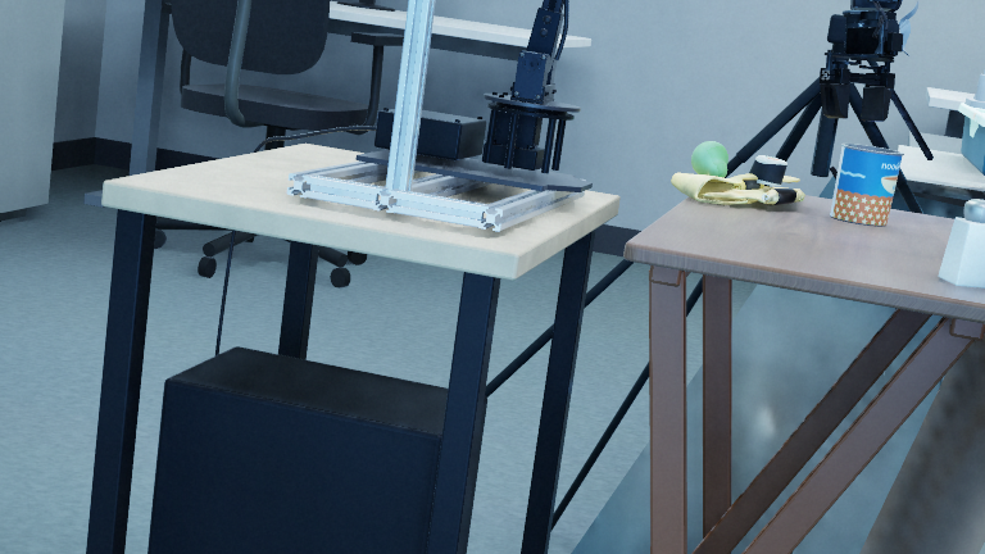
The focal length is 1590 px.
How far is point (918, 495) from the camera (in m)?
1.63
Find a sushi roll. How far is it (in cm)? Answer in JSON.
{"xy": [767, 166], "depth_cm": 177.2}
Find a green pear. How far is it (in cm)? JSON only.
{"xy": [715, 153], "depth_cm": 175.6}
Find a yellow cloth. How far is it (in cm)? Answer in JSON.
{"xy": [697, 190], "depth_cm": 168.7}
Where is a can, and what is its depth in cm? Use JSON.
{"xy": [850, 198], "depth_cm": 168.7}
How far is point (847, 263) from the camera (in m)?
1.40
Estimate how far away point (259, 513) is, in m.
1.51
